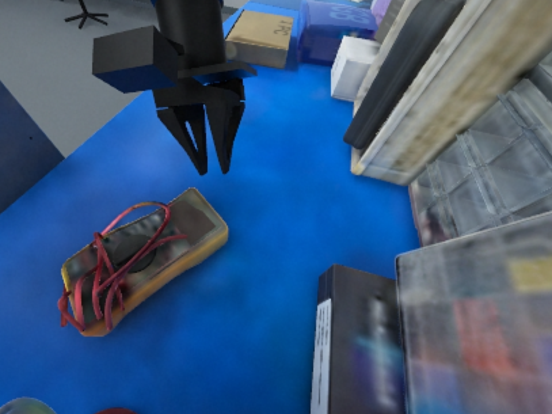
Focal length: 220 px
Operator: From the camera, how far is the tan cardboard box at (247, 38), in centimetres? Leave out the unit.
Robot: 54.7
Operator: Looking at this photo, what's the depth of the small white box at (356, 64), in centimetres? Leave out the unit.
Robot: 47.6
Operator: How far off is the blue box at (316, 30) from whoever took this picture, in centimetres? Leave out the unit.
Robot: 55.5
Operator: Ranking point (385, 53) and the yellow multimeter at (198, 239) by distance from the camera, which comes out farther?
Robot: point (385, 53)
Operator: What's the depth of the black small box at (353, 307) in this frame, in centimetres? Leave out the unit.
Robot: 23.7
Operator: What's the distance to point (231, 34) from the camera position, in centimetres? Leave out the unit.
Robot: 54.8
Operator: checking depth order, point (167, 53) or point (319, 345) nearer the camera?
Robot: point (167, 53)
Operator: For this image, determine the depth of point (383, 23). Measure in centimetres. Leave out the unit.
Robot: 52.8
